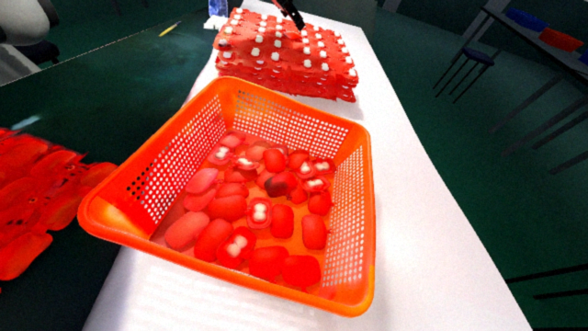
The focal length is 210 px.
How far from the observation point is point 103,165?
0.32 metres

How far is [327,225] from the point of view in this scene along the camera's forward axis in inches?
12.77

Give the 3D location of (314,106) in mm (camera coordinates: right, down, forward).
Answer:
(52, -149, 524)

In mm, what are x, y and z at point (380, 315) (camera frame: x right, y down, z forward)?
(111, 192, 266)

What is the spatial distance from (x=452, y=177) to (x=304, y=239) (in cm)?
195.3

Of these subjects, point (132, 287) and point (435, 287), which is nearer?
point (132, 287)

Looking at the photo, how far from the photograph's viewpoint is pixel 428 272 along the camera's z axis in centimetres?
31.6

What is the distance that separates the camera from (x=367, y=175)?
0.29m

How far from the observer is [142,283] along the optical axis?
0.764 ft

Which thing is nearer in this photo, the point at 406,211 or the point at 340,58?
the point at 406,211

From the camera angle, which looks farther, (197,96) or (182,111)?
(197,96)

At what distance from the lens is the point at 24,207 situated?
0.882 ft

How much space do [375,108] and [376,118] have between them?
43 mm

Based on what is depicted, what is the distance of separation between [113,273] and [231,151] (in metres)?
0.22

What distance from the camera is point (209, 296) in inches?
9.41

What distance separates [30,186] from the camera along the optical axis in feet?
0.93

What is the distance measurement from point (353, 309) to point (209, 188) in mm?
234
